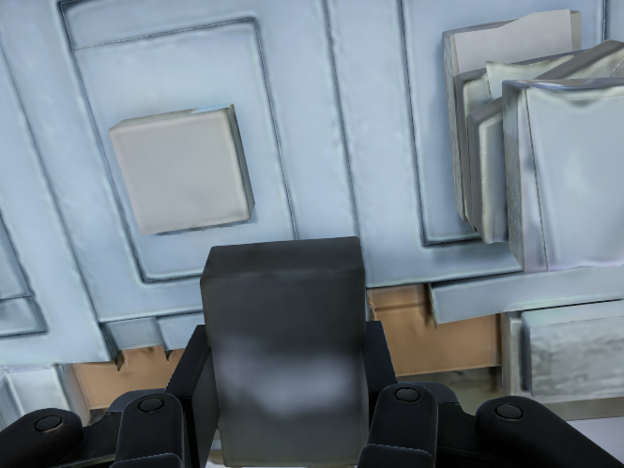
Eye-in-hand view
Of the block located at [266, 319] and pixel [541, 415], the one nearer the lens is pixel [541, 415].
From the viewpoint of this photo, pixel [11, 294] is thirty centimetres away.
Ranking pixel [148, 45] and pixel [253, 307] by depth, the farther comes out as pixel [148, 45].
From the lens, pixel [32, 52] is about twenty-five centimetres away.
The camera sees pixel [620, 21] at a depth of twenty-four centimetres.
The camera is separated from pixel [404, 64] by twenty-five centimetres.
